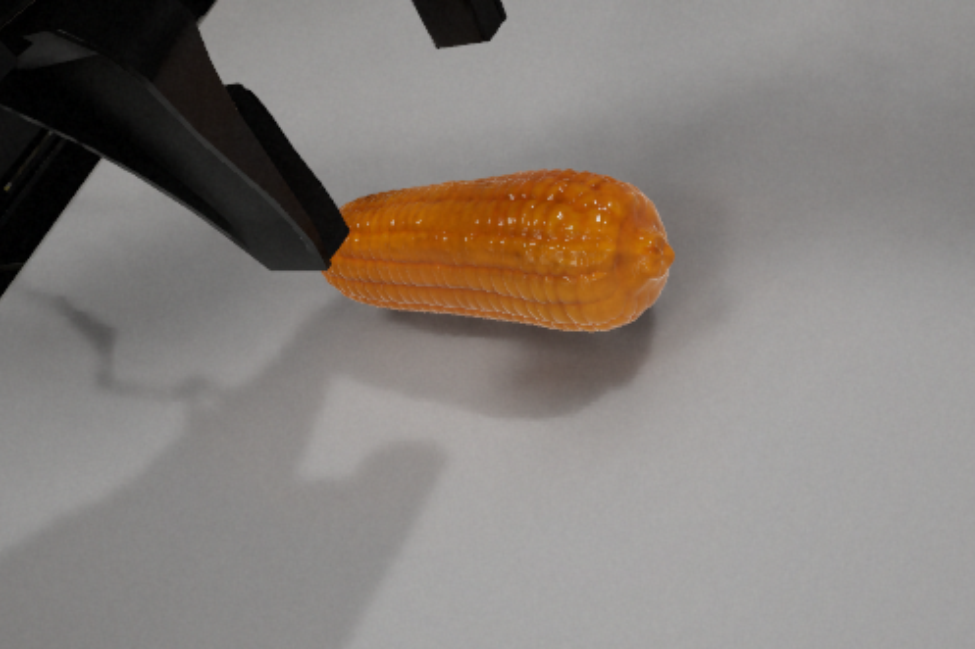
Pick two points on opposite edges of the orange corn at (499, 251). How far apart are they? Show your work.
Actual size ≈ 4.2 cm
Edge pixels: (491, 319), (509, 174)
Size in the image = √((509 − 491)² + (319 − 174)²) = 146 px
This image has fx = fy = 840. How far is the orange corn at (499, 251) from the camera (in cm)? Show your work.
Distance = focal length × actual size / size in the image = 840 × 4.2 / 146 = 24.2 cm
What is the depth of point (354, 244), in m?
0.258
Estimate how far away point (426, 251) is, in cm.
24.1
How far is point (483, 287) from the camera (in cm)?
23.8
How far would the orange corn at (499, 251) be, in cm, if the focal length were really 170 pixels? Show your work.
Distance = focal length × actual size / size in the image = 170 × 4.2 / 146 = 4.9 cm
